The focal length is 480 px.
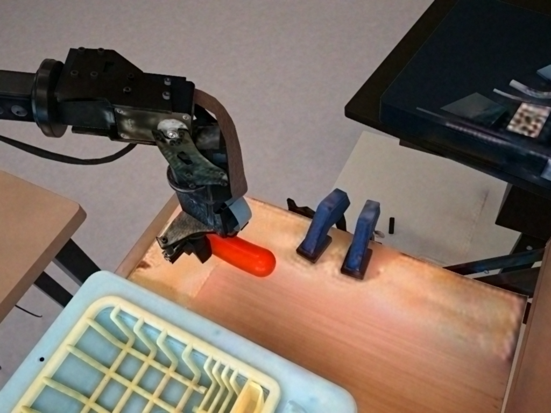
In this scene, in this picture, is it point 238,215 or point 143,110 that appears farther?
point 238,215

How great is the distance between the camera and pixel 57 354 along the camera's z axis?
38.4 centimetres

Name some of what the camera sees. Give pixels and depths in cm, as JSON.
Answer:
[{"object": "yellow dish rack", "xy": [251, 400], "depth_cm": 38.3}]

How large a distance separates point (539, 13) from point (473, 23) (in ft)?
0.34

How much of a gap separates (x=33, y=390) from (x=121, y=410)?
77 millimetres

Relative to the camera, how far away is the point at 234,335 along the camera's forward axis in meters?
0.38

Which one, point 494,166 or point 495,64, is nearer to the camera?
point 494,166

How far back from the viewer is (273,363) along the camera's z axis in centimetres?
36.5

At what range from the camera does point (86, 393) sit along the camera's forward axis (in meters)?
0.42

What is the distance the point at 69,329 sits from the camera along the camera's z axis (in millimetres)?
404

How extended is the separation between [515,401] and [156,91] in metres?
0.31

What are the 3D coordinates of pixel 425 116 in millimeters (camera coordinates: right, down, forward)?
(209, -125, 661)

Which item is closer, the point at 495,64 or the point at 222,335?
the point at 222,335

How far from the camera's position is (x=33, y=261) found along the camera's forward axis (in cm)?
57.5

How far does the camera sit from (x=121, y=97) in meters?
0.29

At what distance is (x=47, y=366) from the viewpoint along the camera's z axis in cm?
38.0

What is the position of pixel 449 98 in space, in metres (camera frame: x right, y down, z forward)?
(0.246, -0.154, 0.675)

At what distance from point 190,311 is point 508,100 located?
20.72 inches
